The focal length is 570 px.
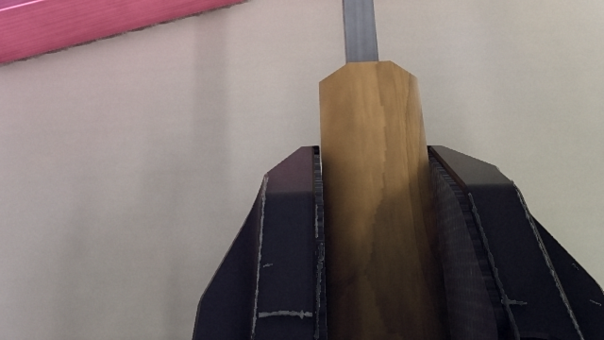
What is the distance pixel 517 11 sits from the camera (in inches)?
7.81

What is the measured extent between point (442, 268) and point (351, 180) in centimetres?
2.0

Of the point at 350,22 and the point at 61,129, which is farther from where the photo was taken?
the point at 61,129

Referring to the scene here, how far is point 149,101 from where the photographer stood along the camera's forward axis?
7.27 inches

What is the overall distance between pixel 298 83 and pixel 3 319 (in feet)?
0.36

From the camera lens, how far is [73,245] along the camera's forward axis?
0.16 metres

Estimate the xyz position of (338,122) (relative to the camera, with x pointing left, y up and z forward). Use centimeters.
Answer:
(-0.6, 0.9, 10.2)

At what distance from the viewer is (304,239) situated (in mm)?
70

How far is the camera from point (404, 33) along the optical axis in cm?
19.5

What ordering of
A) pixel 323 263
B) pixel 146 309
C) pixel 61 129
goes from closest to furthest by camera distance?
pixel 323 263, pixel 146 309, pixel 61 129

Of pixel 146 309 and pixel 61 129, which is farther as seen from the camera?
pixel 61 129

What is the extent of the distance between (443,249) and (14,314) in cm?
11.6

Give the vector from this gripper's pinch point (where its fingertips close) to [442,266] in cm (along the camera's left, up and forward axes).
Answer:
(-0.9, -1.8, -1.7)

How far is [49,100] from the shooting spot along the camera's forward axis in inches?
7.35

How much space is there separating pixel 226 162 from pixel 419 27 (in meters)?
0.08

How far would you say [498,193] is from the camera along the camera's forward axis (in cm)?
7.7

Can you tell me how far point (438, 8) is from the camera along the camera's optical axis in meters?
0.20

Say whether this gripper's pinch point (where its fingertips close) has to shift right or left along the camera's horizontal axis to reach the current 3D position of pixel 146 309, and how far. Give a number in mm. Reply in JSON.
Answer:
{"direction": "left", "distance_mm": 54}

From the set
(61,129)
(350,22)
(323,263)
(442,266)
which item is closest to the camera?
(323,263)

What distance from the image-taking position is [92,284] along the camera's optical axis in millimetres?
153

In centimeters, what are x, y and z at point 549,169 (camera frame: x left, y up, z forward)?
(-7.2, 0.0, 16.5)

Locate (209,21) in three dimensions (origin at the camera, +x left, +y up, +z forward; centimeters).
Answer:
(3.3, 5.3, 20.3)

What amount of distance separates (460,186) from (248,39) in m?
0.13

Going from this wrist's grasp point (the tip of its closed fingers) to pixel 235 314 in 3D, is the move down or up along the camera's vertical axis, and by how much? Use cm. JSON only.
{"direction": "down", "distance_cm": 2.0}

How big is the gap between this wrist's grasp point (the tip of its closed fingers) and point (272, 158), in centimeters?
6.6

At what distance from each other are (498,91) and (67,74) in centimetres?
14.2

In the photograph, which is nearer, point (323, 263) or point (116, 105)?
point (323, 263)
